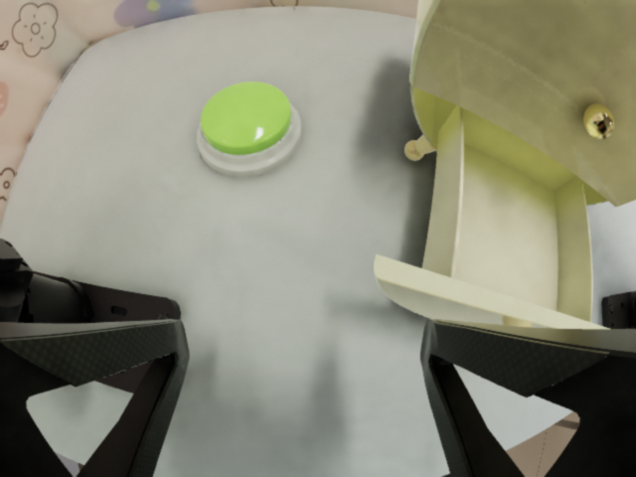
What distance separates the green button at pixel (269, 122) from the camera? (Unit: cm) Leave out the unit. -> 18.2
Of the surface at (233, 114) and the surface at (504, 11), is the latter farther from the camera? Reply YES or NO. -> NO.
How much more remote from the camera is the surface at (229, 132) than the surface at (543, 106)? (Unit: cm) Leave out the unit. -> 6.7
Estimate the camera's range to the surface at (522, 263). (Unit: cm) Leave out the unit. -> 16.5
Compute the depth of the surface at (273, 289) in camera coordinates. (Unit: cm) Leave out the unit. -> 18.0
